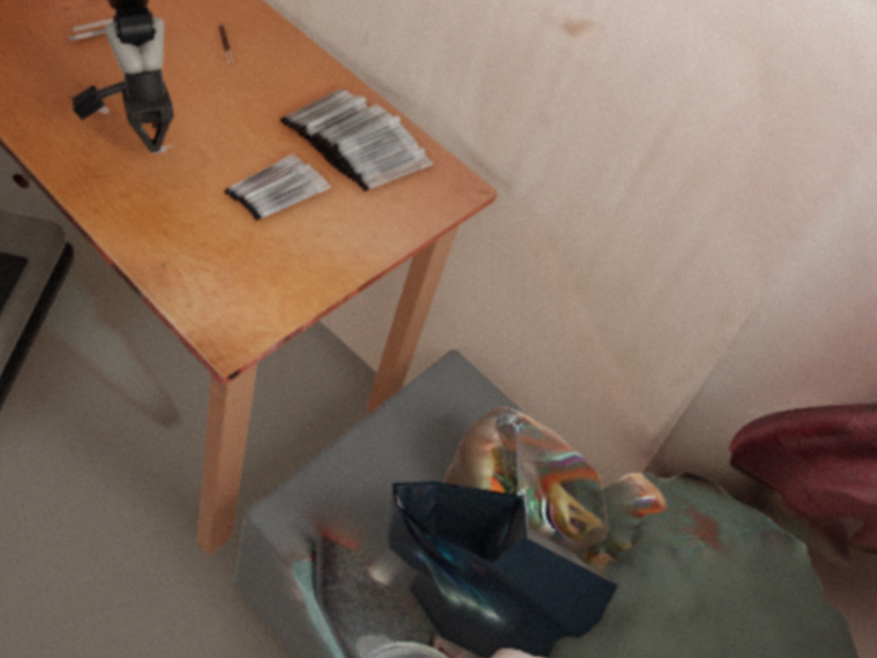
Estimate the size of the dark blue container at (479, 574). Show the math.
Physical size ≈ 35.0 cm
Edges: (394, 483), (559, 639)
Size in pixels = sqrt((559 - 394)^2 + (639 - 483)^2) = 227 px
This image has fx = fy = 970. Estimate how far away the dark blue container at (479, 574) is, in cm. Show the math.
Distance from the camera = focal length * physical size / size in pixels = 970 * 35.0 / 227 = 149.6 cm
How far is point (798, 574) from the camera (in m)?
1.534
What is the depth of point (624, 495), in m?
1.622
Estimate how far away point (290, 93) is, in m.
1.772
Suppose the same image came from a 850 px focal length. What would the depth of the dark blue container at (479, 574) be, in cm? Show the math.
Distance from the camera = focal length * physical size / size in pixels = 850 * 35.0 / 227 = 131.1 cm
